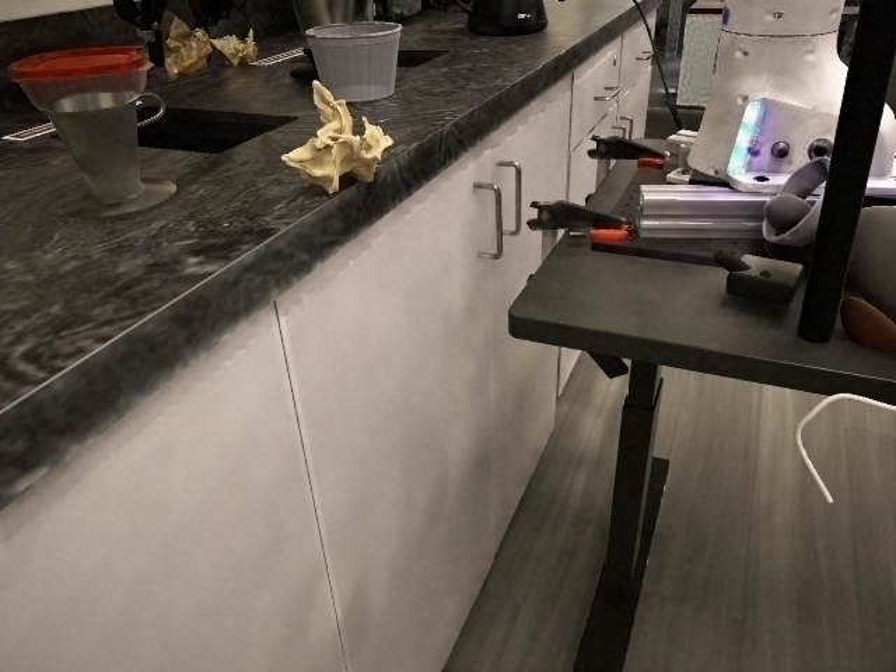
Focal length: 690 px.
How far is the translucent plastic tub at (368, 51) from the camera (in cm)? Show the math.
Real size ≈ 9.8 cm
Edge pixels: (315, 62), (397, 62)
Size in pixels = 397 - 315 = 82 px
Depth = focal length · real size / size in pixels = 690 · 9.8 / 82 = 82.5 cm
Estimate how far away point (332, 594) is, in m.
0.705
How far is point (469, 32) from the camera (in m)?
1.293
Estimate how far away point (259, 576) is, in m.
0.572
